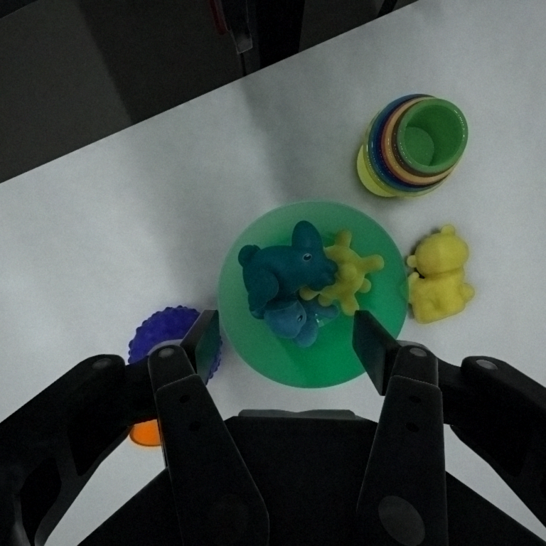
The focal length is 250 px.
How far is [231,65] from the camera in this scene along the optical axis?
0.819 m

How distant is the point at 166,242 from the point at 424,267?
27.6cm

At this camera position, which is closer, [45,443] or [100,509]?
[45,443]

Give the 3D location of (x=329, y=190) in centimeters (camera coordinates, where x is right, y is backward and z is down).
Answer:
(6.1, -26.9, -9.0)

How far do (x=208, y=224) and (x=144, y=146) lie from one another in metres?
0.105

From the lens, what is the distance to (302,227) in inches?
7.44

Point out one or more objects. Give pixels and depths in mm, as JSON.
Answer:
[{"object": "small green container", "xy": [429, 144], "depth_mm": 223}, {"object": "yellow toy", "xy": [439, 253], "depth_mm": 241}, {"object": "yellow container", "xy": [377, 189], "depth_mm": 250}, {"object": "teal toy", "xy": [306, 265], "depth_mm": 181}]

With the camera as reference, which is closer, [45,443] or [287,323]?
[45,443]

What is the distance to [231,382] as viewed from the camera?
0.293 m

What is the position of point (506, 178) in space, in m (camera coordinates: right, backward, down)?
(0.251, -0.267, -0.102)

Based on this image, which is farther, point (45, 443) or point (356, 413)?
point (356, 413)

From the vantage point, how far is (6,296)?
0.283 meters

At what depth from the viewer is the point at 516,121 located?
26.1 cm

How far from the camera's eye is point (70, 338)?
28.8 cm

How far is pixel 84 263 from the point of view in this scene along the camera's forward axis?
0.278 meters

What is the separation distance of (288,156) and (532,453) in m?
0.269

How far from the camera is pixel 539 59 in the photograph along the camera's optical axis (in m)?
0.254

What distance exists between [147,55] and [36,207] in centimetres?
85.8
